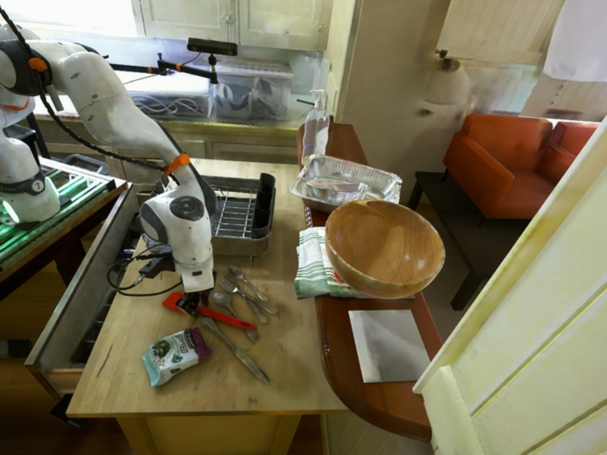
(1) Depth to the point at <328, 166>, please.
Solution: Around 1.207 metres.
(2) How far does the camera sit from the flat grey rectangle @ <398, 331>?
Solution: Around 0.767 metres.
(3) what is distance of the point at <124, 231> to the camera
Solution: Around 1.337 metres.
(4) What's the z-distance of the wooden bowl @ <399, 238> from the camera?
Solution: Around 0.922 metres.
